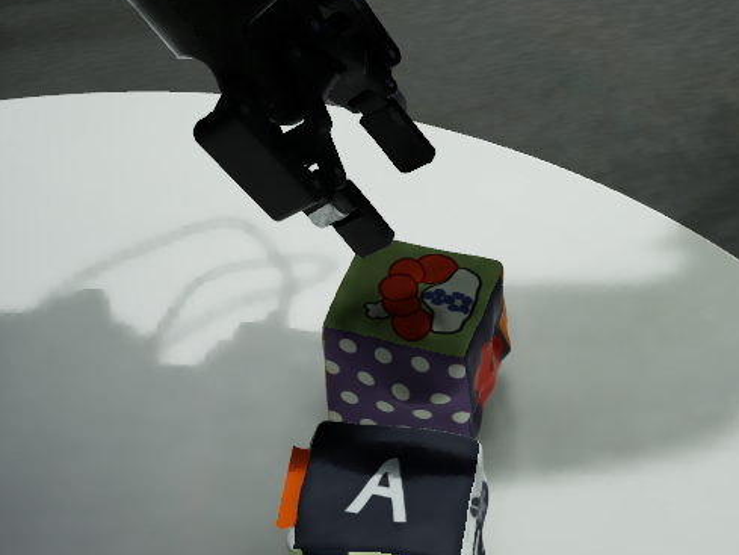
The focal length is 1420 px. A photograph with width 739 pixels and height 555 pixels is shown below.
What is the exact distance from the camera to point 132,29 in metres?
2.50

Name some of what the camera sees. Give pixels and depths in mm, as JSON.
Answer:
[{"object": "square plush toy", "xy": [366, 484], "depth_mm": 618}]

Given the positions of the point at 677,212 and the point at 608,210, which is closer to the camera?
the point at 608,210

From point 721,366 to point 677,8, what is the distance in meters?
1.86

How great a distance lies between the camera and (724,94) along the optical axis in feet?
7.60

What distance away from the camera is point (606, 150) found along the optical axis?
220.1cm

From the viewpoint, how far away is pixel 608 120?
2.26m

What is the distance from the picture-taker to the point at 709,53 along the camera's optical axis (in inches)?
94.95

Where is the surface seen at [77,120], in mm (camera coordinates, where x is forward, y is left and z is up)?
(984, 202, 109)

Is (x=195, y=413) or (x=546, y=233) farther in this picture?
(x=546, y=233)

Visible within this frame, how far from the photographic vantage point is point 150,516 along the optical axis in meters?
0.71

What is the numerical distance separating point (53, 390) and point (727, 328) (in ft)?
1.25

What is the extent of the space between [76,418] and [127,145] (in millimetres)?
253

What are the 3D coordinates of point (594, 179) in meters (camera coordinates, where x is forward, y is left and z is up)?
(2.145, -0.342, 0.149)

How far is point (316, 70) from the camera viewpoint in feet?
2.15

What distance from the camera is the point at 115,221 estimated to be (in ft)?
2.94

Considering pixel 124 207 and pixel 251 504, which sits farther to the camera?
pixel 124 207

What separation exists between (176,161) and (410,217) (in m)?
0.17
